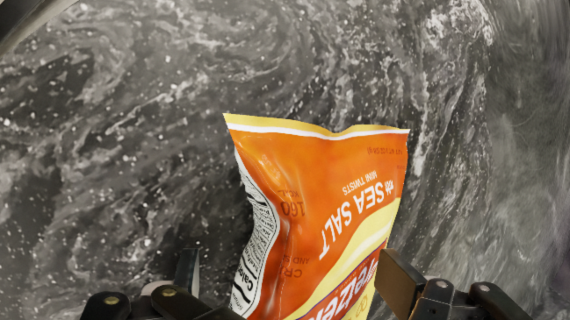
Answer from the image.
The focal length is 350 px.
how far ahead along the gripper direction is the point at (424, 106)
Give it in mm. That'd be 41 millimetres.
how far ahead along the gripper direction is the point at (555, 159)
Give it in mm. That'd be 136 millimetres.
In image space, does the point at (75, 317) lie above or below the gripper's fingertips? The point at (75, 317) appears below the gripper's fingertips in the image.
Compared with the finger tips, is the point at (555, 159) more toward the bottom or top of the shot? The point at (555, 159) is nearer the top of the shot than the finger tips.
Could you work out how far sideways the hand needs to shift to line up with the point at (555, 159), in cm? That's 37.6 centimetres to the right.
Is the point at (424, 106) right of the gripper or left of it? Pretty sure it's right.
